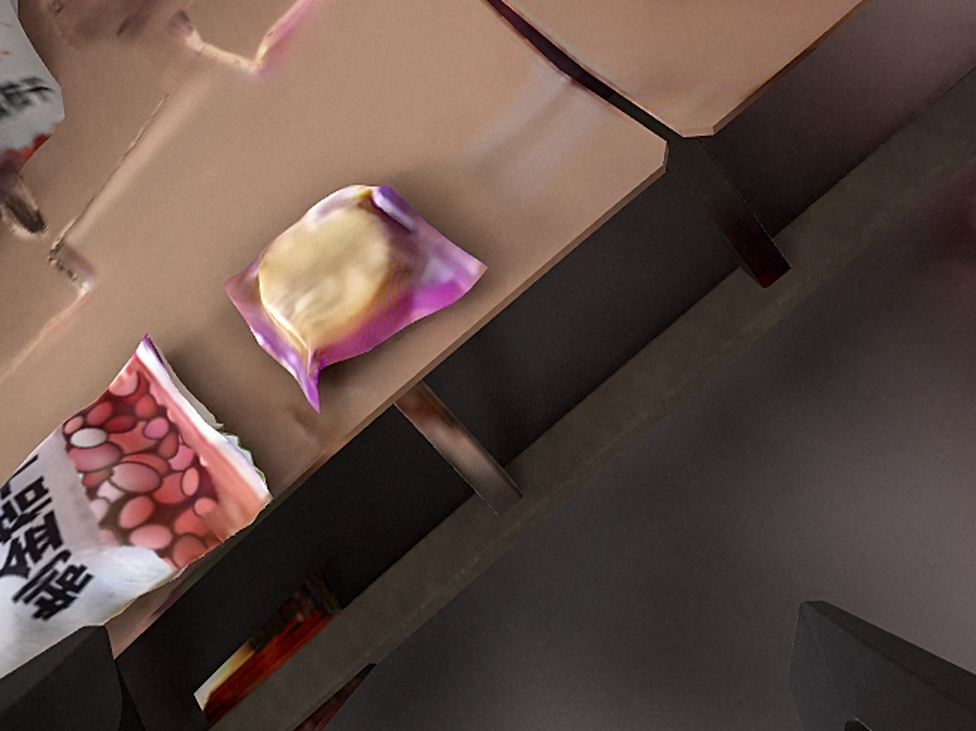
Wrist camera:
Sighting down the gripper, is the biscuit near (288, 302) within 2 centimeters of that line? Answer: no
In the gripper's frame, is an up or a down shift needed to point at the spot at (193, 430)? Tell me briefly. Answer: Shift down.
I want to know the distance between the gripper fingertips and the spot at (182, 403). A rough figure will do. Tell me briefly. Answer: 14 centimeters, roughly.
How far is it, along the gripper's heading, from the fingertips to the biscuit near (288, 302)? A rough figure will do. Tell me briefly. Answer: Estimated 13 centimeters.
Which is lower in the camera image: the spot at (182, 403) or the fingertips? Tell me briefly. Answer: In the camera image, the fingertips appear lower than the spot at (182, 403).
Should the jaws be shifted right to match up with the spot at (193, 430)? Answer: no
